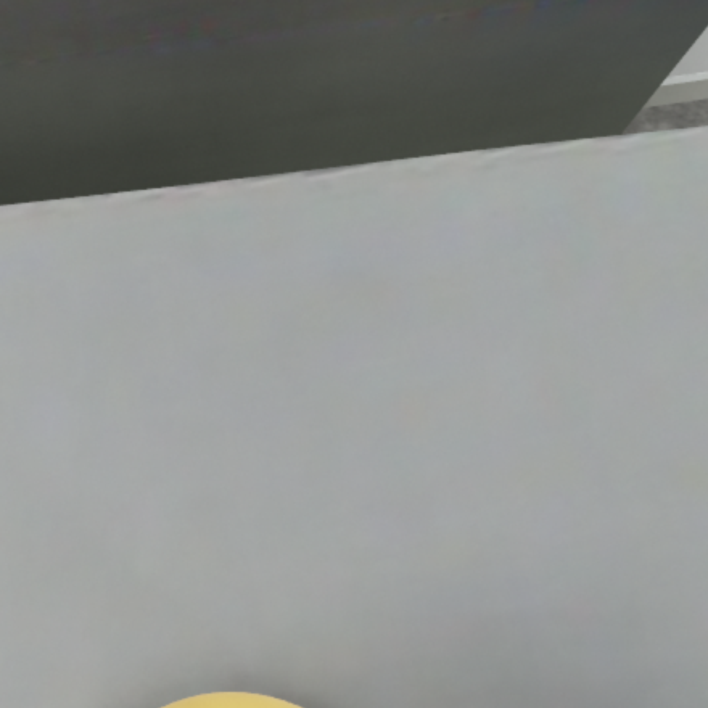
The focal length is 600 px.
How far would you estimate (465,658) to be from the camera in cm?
16.1

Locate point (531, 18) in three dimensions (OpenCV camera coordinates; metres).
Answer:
(0.219, -0.478, 1.133)

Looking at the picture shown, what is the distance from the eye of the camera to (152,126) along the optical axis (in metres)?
0.998

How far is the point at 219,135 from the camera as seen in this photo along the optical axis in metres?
1.069

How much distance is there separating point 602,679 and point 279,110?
104.6cm

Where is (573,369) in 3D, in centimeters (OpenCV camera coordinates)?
(6.1, 1.0, 21.6)

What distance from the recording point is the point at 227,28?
3.028 ft

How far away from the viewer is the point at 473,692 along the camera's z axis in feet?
0.515

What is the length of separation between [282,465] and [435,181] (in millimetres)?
122

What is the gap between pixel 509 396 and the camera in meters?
0.205

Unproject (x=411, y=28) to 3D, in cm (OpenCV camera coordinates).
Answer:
(4.3, -45.9, 105.4)

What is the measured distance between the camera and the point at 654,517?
7.74 inches

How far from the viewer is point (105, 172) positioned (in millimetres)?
1032

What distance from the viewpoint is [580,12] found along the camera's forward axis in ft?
3.808
